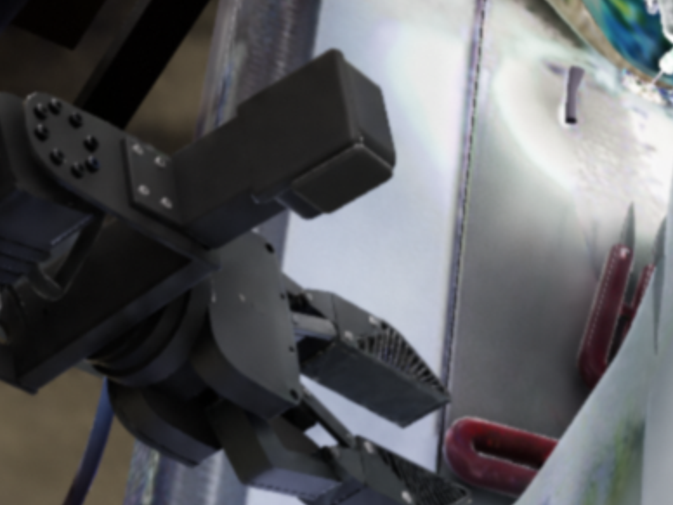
(1) Tell me the distance from the viewpoint to the red thread snips at column 474, row 431. Answer in cm. Return JSON.
Solution: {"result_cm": 111.5}
(2) Need to know the nearer one: pixel column 219, row 37 or pixel column 326, row 125. Return JSON.
Solution: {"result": "pixel column 326, row 125"}
(3) Give me the range from the camera to pixel column 663, row 72. Answer in cm. Return JSON.
Solution: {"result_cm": 130.3}
(4) The red thread snips at column 474, row 431 to pixel column 663, row 72, how far in cm? Return JSON.
Solution: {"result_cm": 26.9}
(5) What's the depth to pixel column 394, row 200 in cm? Return JSON.
Solution: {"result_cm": 119.8}
(6) How far is pixel column 326, row 125 to pixel column 441, row 47 in cm? Return JSON.
Solution: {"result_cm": 39.4}
